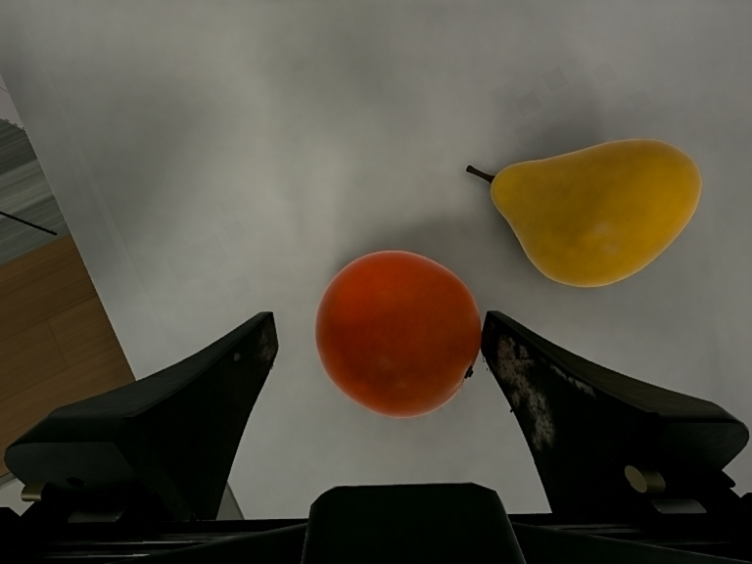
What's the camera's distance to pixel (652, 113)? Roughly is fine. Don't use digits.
seven inches
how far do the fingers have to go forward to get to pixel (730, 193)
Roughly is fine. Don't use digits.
three inches
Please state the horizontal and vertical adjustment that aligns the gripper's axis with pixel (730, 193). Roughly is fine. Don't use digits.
ten inches right / two inches up
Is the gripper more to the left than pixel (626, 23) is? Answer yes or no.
yes
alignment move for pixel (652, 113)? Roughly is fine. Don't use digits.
eight inches right / four inches up
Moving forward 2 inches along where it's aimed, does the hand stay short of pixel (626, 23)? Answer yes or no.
yes
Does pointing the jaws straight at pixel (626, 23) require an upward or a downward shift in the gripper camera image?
up
